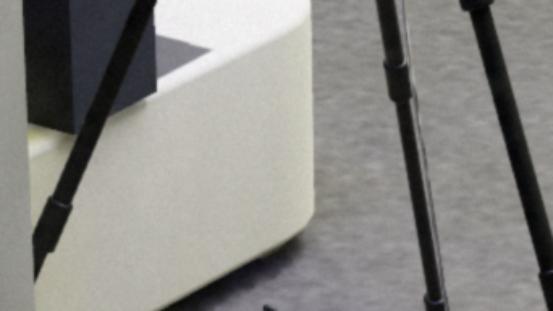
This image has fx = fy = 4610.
I need to know which of pixel (20, 156) and pixel (291, 167) is farther from the camera. Reply in plain English. Answer: Pixel (291, 167) sits farther back.
does pixel (186, 235) exceed 4 meters in distance from the camera
Reply YES or NO. Answer: YES
Camera-to-pixel (371, 290) range? Reply in plain English. Answer: Roughly 5.05 meters.
